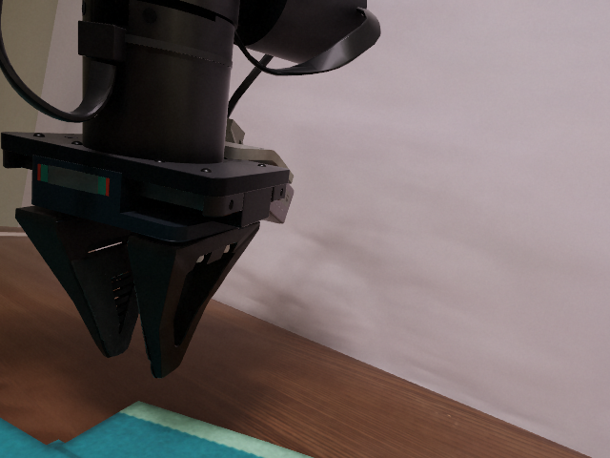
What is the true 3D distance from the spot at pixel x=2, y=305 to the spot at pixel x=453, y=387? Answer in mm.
about 380 millimeters
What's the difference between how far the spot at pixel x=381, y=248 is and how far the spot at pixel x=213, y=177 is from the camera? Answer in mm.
about 262 millimeters
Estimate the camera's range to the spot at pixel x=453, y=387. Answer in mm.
about 358 millimeters
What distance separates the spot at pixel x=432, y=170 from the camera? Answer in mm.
about 381 millimeters
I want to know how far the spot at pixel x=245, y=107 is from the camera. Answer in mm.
about 509 millimeters
